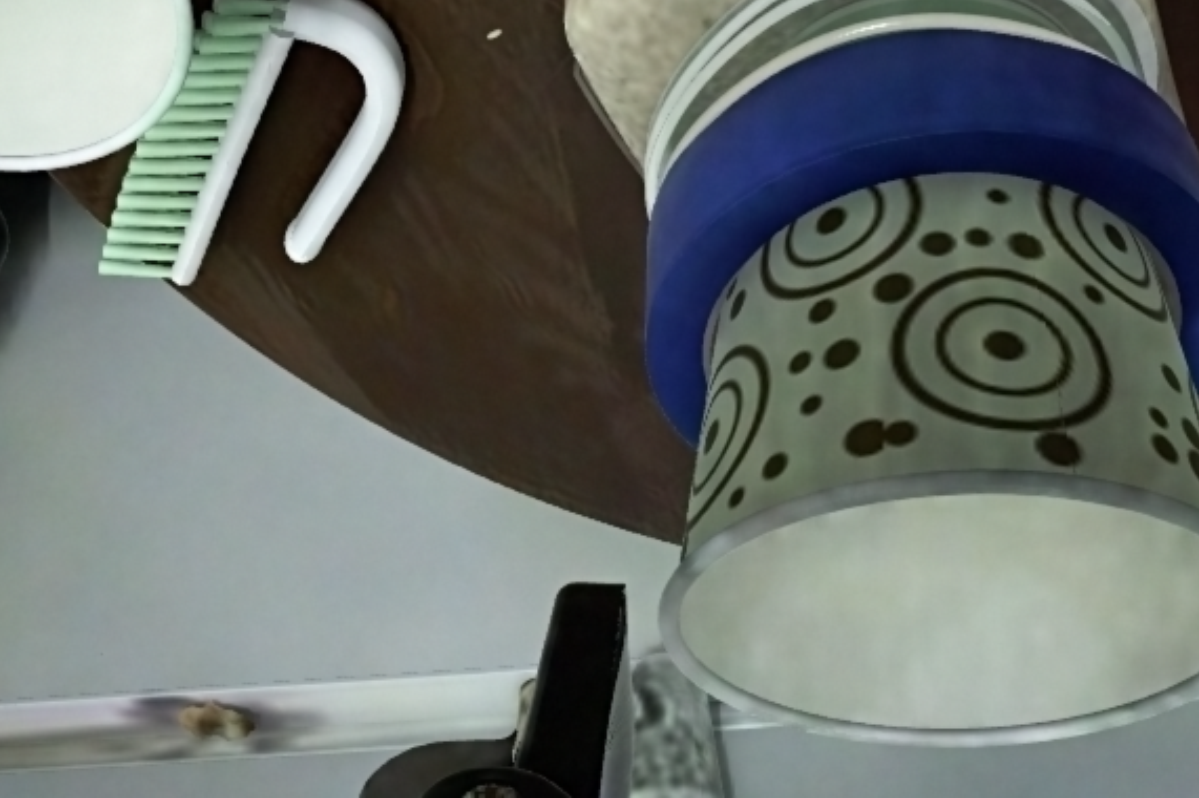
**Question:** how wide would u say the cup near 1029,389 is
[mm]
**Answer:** 78 millimetres.

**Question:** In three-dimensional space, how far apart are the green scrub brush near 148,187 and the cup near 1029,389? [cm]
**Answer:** 30.7 centimetres.

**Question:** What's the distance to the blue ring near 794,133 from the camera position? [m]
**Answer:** 0.228 metres.

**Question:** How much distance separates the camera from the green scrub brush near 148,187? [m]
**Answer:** 0.428 metres.

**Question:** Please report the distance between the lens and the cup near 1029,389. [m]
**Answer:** 0.196 metres.

